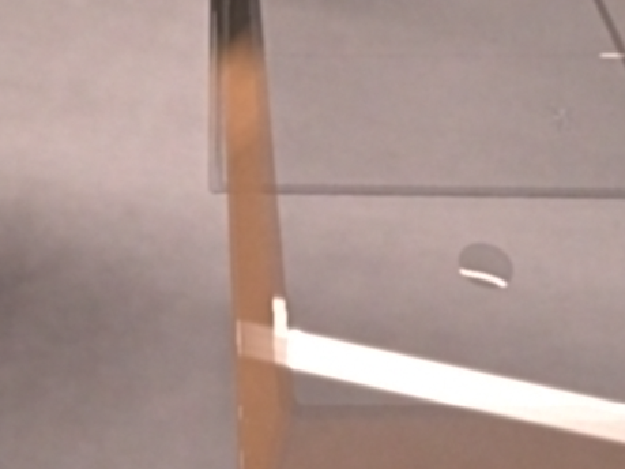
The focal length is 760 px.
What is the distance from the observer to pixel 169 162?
9.37 inches

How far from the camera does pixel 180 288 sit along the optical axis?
0.694 ft

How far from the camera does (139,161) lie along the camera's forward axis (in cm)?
23.7

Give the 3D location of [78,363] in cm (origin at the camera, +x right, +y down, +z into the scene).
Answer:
(-6.3, 3.4, 19.3)

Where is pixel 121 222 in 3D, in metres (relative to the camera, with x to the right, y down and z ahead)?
(-0.058, -0.003, 0.222)

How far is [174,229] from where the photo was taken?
22.3 cm

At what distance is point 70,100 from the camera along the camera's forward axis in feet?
0.816

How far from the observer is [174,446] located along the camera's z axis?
0.185 m

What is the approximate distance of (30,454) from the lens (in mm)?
178

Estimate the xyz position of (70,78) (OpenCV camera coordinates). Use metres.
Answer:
(-0.086, -0.055, 0.255)

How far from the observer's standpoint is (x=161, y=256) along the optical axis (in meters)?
0.217

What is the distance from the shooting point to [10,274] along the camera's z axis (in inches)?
8.11
